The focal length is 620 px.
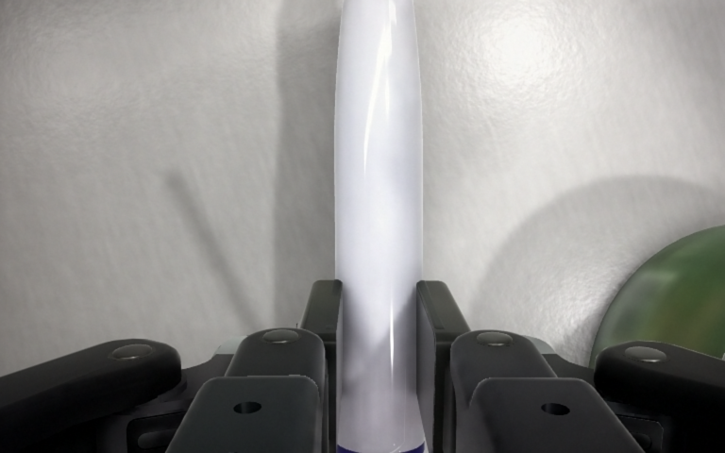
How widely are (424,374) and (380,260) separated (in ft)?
0.080

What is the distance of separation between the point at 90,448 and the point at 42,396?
0.020 metres

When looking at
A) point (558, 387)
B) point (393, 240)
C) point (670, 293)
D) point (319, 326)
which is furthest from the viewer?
point (670, 293)

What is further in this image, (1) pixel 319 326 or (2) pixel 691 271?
(2) pixel 691 271

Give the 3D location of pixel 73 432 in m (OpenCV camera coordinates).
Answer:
(-0.038, 0.027, 0.080)

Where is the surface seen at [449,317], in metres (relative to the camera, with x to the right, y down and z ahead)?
(0.015, 0.015, 0.102)

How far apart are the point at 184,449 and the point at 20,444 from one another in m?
0.027

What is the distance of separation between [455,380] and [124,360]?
4.2 cm

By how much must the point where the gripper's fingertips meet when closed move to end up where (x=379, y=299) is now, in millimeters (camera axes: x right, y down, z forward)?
(0, -8, -10)

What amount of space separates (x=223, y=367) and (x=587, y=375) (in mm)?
51

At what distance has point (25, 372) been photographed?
2.87 inches

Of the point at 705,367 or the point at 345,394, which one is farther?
the point at 345,394

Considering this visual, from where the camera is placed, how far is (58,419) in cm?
6.7

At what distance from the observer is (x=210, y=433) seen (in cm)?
5.0

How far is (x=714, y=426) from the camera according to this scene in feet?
0.225

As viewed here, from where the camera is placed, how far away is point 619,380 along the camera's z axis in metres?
0.076

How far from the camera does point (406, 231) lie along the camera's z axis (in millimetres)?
123

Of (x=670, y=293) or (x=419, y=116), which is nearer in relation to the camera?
(x=419, y=116)

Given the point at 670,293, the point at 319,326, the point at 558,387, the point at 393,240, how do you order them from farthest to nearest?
the point at 670,293, the point at 393,240, the point at 319,326, the point at 558,387

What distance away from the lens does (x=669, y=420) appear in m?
0.075

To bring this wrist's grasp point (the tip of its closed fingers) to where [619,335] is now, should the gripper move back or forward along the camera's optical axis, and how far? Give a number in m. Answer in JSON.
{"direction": "forward", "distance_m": 0.035}

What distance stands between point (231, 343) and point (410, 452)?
0.047m

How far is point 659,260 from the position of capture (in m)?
0.174

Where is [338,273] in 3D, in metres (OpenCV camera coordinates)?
(-0.005, 0.010, 0.127)

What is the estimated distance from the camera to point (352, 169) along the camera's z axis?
12.3 centimetres

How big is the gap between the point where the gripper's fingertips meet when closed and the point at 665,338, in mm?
70

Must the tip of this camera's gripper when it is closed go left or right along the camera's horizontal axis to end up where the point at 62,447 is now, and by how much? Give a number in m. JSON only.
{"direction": "left", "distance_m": 0.041}
